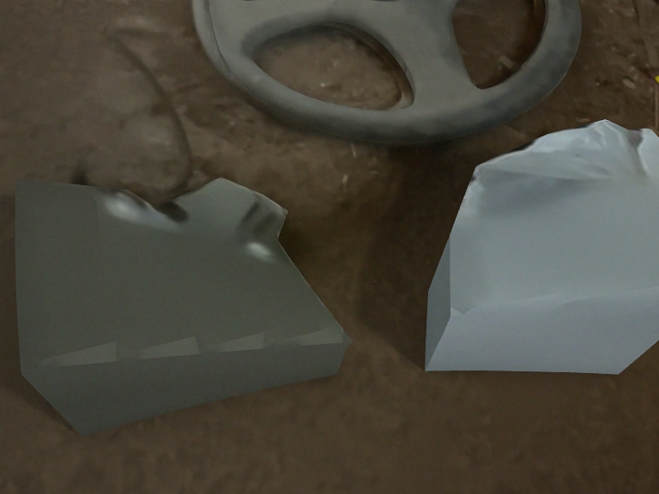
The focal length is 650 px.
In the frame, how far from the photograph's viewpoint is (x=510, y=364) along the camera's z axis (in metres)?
0.550

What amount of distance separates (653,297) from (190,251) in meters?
0.340

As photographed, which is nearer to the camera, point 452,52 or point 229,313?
point 229,313

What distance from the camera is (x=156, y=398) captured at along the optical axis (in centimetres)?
49.1

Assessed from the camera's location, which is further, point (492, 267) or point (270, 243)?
point (270, 243)

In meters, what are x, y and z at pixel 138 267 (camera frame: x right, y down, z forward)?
(-0.140, 0.015, 0.479)

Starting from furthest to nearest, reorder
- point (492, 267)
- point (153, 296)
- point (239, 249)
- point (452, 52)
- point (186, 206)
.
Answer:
point (452, 52), point (186, 206), point (239, 249), point (492, 267), point (153, 296)

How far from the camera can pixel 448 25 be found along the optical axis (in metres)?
0.737

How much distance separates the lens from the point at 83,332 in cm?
40.6

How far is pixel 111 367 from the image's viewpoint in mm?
417

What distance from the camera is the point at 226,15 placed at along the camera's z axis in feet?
2.467

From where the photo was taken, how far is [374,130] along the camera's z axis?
66.9cm

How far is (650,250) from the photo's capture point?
471 mm

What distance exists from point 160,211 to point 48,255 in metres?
0.115

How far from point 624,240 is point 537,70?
30.9 cm

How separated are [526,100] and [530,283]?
299 mm

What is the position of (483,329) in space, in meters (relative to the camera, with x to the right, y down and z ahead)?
(0.116, 0.062, 0.491)
